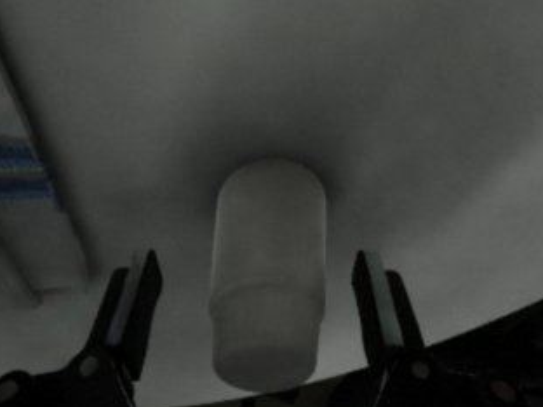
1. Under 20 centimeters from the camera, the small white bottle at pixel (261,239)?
Yes.
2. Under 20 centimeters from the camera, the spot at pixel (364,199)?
Yes.
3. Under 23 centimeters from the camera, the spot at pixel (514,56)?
Yes.
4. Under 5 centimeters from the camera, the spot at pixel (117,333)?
No.
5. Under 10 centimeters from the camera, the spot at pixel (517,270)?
No.
